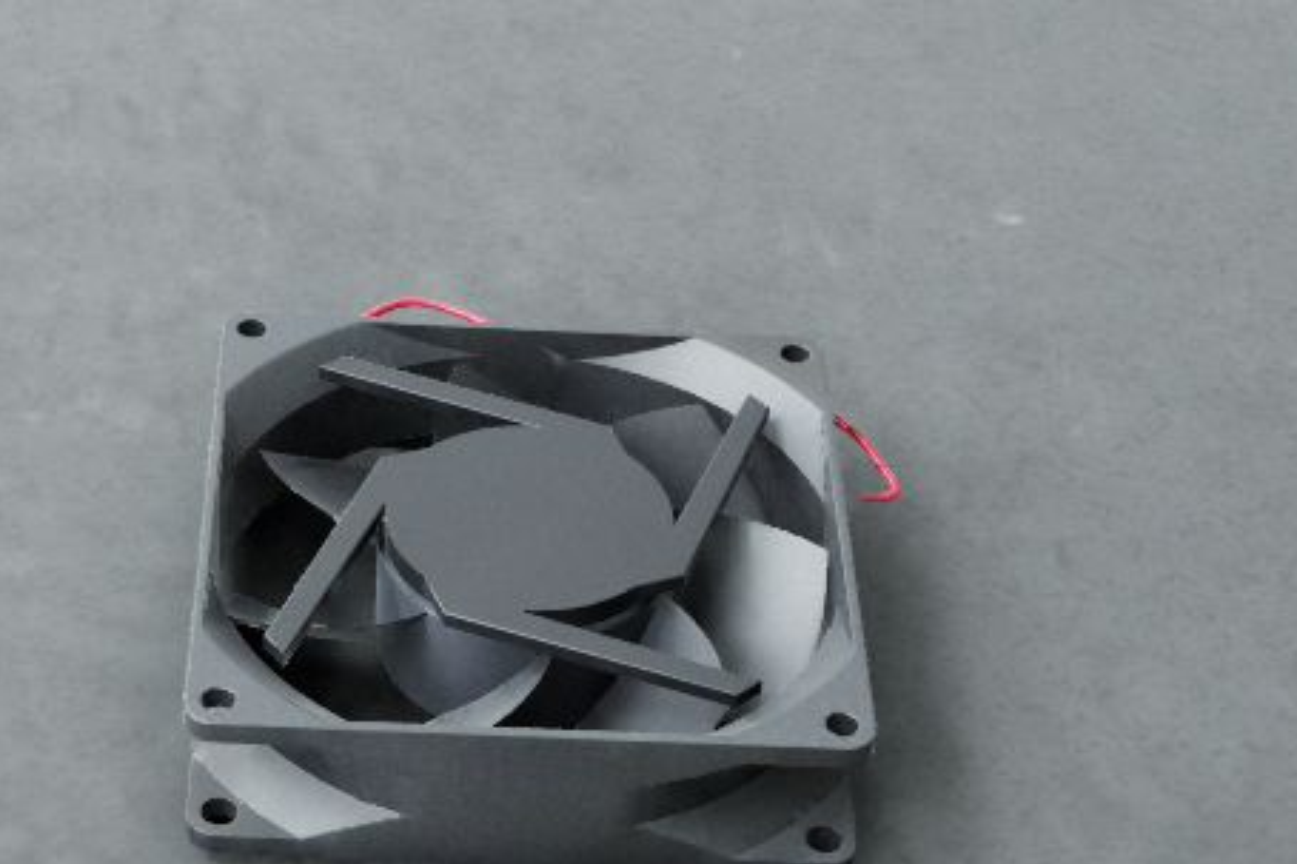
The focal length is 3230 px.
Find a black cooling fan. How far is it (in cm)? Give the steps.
Location: (560, 648)
Edge pixels: (196, 563), (860, 626)
Apparent span = sqrt((860 - 196)**2 + (626 - 563)**2) = 667 px
Physical span ~ 9.7 cm
Depth = focal length * physical span / apparent span = 3230 * 9.7 / 667 = 47.0 cm
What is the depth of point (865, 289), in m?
0.56
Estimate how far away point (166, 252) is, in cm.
54.9
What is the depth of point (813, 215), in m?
0.57
